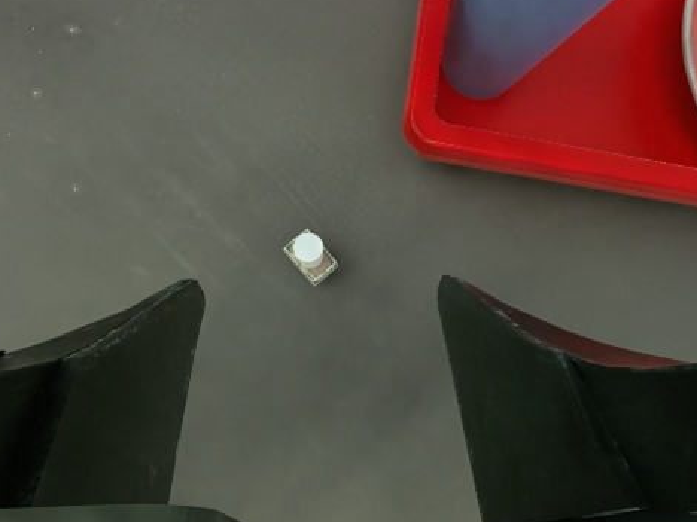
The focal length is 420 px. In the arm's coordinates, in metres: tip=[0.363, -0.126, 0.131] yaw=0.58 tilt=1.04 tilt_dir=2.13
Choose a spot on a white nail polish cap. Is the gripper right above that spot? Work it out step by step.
White nail polish cap: at (303, 249)
Going straight down, the gripper lands at: (323, 292)
Offset right in the picture ≈ -0.010 m
Offset up in the picture ≈ 0.020 m
Picture right, in the arm's axes = (cos(yaw), sin(yaw)) = (cos(0.58), sin(0.58)) = (0.836, 0.548)
Picture up, in the arm's axes = (-sin(yaw), cos(yaw)) = (-0.548, 0.836)
Move = offset right × picture right + offset up × picture up = -0.010 × (0.836, 0.548) + 0.020 × (-0.548, 0.836) = (-0.019, 0.011) m
Goal = tip + move = (0.363, -0.126) + (-0.019, 0.011) = (0.344, -0.115) m
Length of the move = √((-0.019)² + 0.011²) = 0.022 m
Lined up (within 0.02 m)? 0.022 ≥ 0.02, so no
